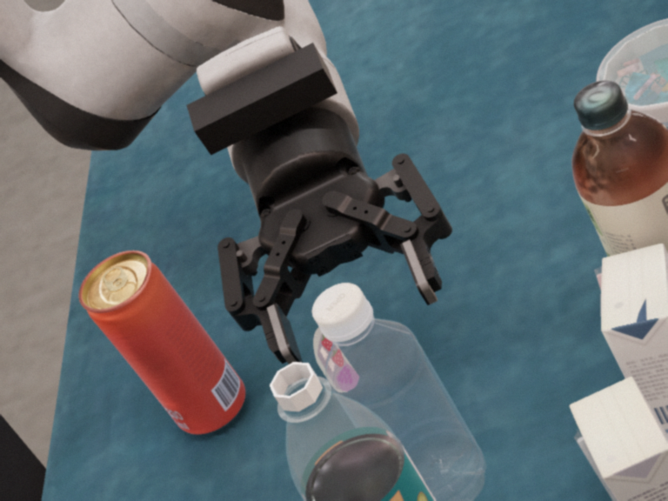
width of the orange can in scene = 56 mm
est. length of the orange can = 152 mm
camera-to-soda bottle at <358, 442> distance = 907 mm
